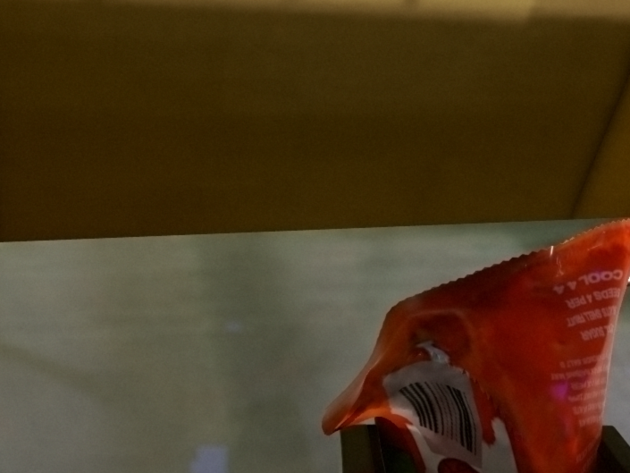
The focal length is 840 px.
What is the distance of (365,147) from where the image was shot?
72.1cm

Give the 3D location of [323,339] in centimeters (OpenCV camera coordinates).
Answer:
(0.4, 4.0, 32.5)

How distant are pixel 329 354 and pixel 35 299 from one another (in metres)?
0.112

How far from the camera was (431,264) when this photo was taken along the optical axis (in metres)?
0.374

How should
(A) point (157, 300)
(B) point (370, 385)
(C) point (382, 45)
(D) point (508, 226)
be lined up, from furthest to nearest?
(C) point (382, 45) → (D) point (508, 226) → (A) point (157, 300) → (B) point (370, 385)

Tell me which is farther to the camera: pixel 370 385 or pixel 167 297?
pixel 167 297

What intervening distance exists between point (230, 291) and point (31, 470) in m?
0.108

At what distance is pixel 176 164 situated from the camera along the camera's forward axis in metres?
0.684

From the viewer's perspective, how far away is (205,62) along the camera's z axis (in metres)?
0.636

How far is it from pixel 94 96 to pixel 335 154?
202 millimetres

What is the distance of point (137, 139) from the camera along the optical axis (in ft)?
2.169

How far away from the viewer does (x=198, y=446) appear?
10.83 inches

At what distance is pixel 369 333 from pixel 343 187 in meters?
0.418

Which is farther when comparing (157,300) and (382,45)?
(382,45)

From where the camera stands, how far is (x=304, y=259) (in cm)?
36.3

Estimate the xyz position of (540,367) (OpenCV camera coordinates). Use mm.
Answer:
(37, 22, 137)

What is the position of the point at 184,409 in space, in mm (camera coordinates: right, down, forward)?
(-44, 59, 287)

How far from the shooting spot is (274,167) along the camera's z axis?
71.0 cm

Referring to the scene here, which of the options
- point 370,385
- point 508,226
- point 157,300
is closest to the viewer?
point 370,385

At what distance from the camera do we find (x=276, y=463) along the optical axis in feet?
0.898

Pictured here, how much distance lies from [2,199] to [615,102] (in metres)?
0.533

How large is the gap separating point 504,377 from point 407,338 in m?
0.017
